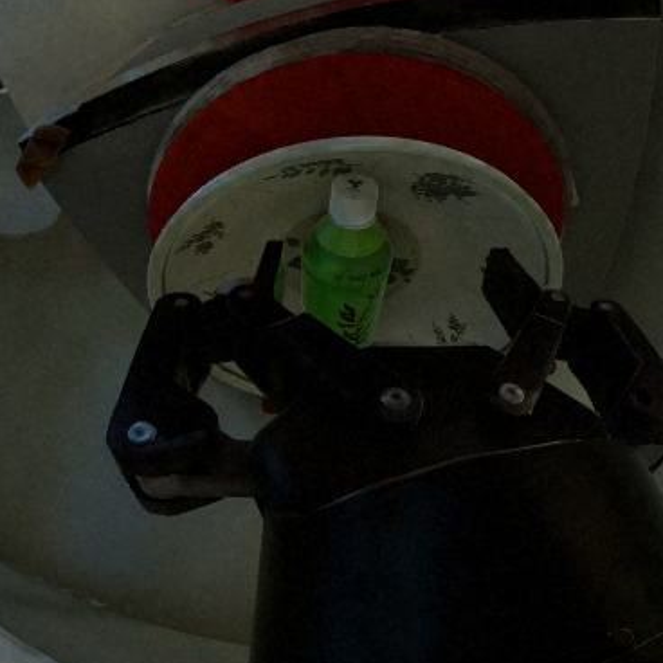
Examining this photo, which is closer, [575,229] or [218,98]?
[218,98]

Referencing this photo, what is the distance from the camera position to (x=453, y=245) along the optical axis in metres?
0.323

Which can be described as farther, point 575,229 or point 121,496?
point 121,496

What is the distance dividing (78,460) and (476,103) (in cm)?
76.1

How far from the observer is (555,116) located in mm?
236

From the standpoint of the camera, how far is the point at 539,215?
0.212 m

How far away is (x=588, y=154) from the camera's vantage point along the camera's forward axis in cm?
26.2

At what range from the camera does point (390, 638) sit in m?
0.034

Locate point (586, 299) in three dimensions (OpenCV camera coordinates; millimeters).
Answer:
(315, -23, 429)

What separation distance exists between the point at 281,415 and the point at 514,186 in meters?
0.184

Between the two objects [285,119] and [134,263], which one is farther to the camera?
[134,263]

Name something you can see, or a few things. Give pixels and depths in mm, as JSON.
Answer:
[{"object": "white bottle cap", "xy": [357, 204], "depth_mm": 231}]

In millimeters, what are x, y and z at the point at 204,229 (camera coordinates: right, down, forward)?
(-92, -71, 271)

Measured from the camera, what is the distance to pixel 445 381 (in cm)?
9.3

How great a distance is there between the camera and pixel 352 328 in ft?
1.017

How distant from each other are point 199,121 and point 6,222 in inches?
29.66

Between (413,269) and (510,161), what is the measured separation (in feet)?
0.429

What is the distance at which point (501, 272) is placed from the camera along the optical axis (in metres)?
0.147
